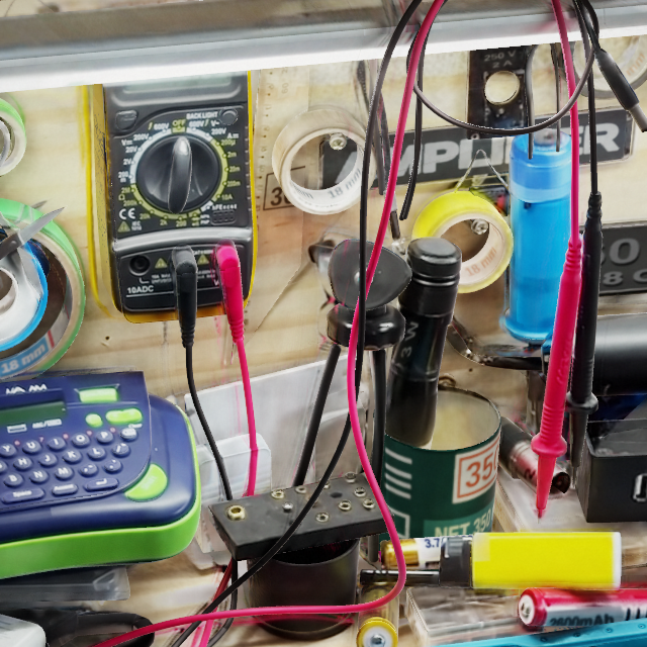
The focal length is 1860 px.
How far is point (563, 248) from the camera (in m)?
0.87
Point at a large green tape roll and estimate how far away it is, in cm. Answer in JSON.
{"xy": [71, 314], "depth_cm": 83.4}
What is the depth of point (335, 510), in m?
0.84
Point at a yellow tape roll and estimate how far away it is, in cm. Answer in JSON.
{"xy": [431, 216], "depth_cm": 86.4}
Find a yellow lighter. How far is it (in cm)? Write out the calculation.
Location: (498, 567)
Edge pixels: (440, 561), (620, 561)
Size in the image = 620 - 440 = 180 px
True size ~ 8.0 cm
Distance from the camera = focal length * true size / size in the image = 1860 * 8.0 / 180 = 82.7 cm
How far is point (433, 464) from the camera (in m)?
0.85
